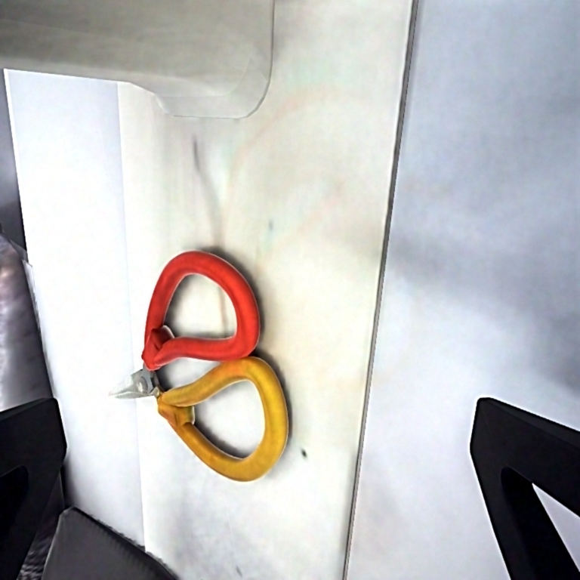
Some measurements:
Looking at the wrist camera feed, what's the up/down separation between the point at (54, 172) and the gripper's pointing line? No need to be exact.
2 centimeters up
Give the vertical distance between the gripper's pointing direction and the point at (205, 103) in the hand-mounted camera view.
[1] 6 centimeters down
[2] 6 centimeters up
[2] 6 centimeters up
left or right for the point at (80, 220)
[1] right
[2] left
[2] left
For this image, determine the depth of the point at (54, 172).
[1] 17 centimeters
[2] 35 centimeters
[2] 35 centimeters
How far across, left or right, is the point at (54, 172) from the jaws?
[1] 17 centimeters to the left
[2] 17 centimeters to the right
[1] 17 centimeters to the left
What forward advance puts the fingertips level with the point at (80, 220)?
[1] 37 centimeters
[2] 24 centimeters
[2] 24 centimeters
